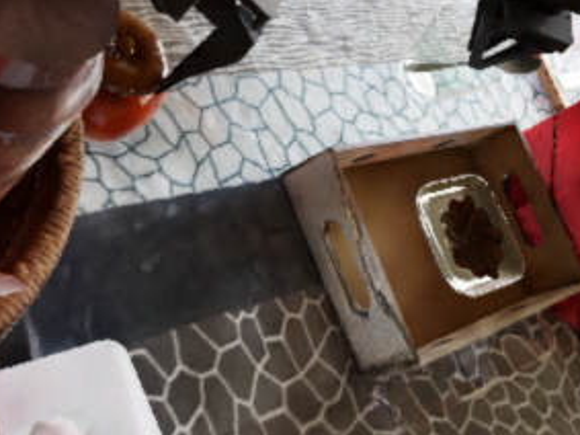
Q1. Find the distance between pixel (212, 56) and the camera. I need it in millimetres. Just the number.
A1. 510

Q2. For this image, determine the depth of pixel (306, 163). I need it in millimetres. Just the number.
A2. 658

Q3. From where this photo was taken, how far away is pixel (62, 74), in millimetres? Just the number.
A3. 353

